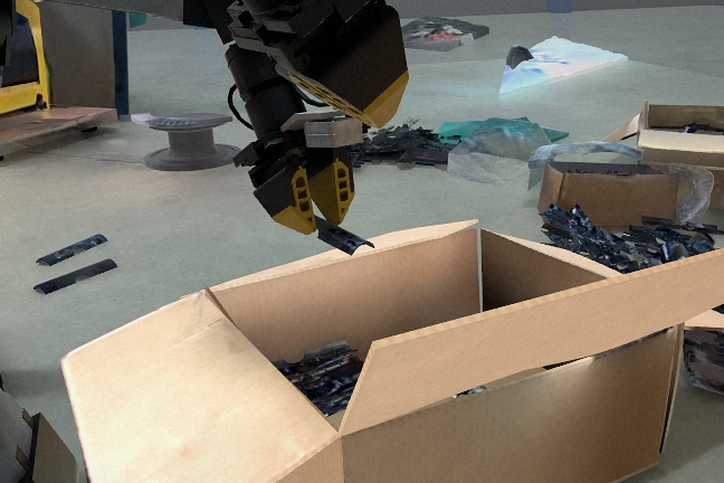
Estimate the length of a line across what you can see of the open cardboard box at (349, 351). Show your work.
Physical size ≈ 50.4 cm
Endpoints: (70, 351), (681, 351)
Size in pixels = 681 - 70 = 611 px
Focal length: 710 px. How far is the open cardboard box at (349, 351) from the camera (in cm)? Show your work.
Depth = focal length * physical size / size in pixels = 710 * 50.4 / 611 = 58.6 cm
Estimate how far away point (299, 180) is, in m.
0.679
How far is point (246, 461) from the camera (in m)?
0.429
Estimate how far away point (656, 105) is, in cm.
151.8
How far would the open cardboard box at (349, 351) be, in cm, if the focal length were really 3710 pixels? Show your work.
Depth = focal length * physical size / size in pixels = 3710 * 50.4 / 611 = 306.0 cm
